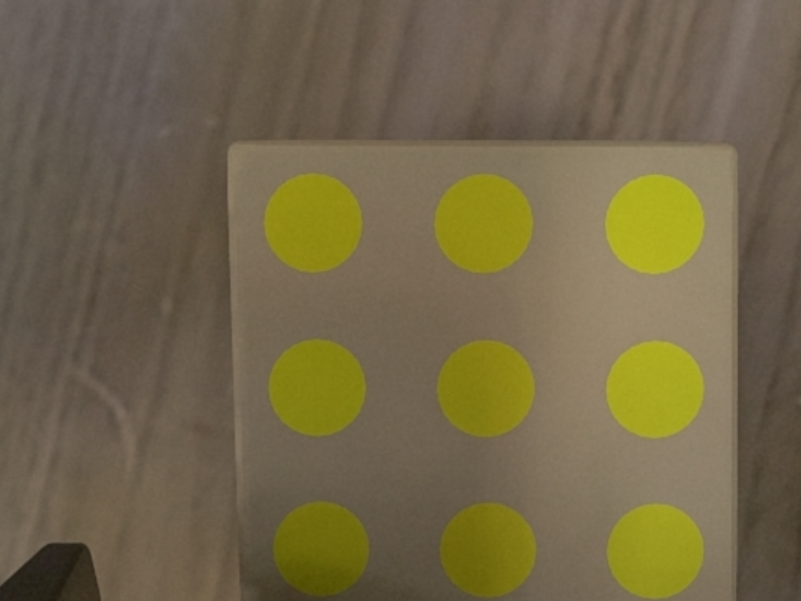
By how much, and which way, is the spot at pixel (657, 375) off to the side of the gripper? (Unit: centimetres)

Right: 1.9 cm.

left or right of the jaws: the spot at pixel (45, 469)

Left.

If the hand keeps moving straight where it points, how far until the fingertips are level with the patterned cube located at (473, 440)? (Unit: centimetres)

About 1.2 cm.

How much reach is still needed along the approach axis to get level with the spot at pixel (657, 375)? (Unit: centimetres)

About 1.5 cm.

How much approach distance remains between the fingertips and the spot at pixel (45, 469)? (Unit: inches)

About 2.2 in.

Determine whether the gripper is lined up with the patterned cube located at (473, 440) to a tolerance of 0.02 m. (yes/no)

Yes.

